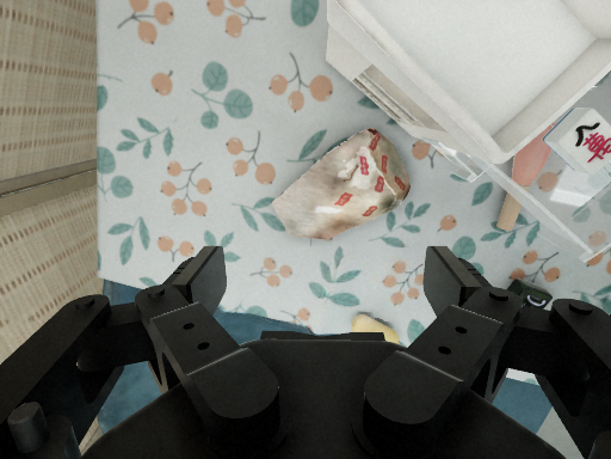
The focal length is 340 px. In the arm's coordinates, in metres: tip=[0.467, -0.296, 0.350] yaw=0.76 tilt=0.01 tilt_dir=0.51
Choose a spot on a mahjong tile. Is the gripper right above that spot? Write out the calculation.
Mahjong tile: at (587, 133)
Where the gripper would land: (322, 166)
Gap right in the image ≈ 0.200 m
Gap up in the image ≈ 0.040 m
Image right, in the arm's axes = (cos(yaw), sin(yaw)) = (cos(0.76), sin(0.76)) = (0.725, 0.689)
Image up, in the arm's axes = (-sin(yaw), cos(yaw)) = (-0.689, 0.725)
Move = gap right * image right + gap up * image up = 0.200 * (0.725, 0.689) + 0.040 * (-0.689, 0.725) = (0.117, 0.167) m
Target = tip + move = (0.467, -0.296) + (0.117, 0.167) = (0.584, -0.129) m
Length of the move = sqrt(0.117^2 + 0.167^2) = 0.204 m
Lined up (within 0.02 m)? 0.204 >= 0.02, so no
